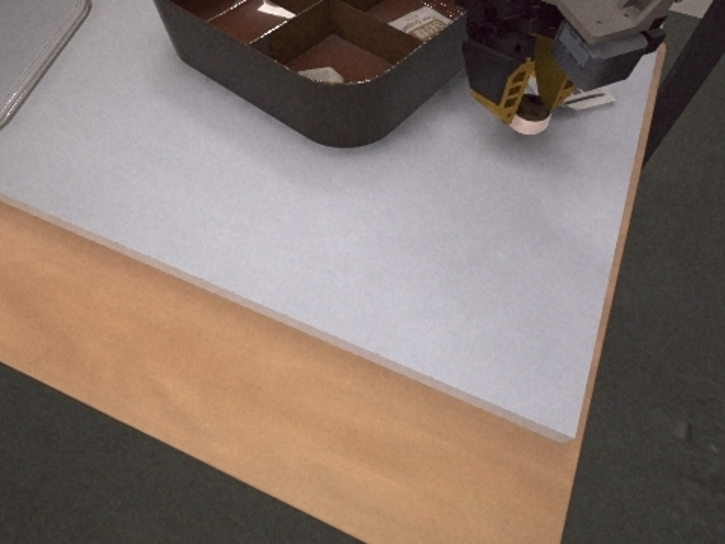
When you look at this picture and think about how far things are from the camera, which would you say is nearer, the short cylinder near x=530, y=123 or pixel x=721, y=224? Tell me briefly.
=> The short cylinder near x=530, y=123, I think.
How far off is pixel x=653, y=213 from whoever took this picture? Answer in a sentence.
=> Its depth is about 1.060 meters.
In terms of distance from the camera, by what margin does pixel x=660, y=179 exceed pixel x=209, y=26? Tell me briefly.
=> 0.753 meters.
